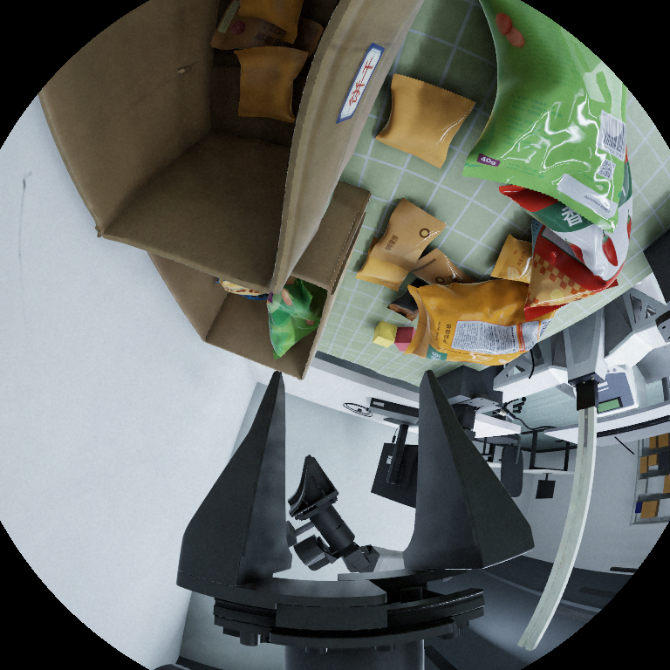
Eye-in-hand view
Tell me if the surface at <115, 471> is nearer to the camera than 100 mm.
No.
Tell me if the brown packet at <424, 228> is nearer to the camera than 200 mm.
No.
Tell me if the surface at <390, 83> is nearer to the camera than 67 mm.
No.
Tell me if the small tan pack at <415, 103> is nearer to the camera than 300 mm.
Yes.
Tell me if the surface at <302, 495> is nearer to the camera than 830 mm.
Yes.
